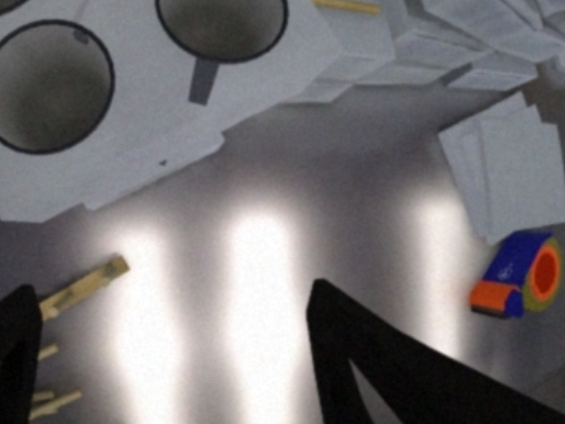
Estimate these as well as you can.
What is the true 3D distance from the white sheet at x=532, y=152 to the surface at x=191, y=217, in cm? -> Straight line: 50.2 centimetres.
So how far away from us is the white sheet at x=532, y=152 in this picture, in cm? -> 55.0 centimetres from the camera.
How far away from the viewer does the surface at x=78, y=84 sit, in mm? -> It's about 168 millimetres away.
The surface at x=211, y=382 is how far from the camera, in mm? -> It's roughly 436 millimetres from the lens.
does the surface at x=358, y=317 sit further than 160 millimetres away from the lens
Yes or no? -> no
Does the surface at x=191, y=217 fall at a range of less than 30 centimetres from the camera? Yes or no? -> no
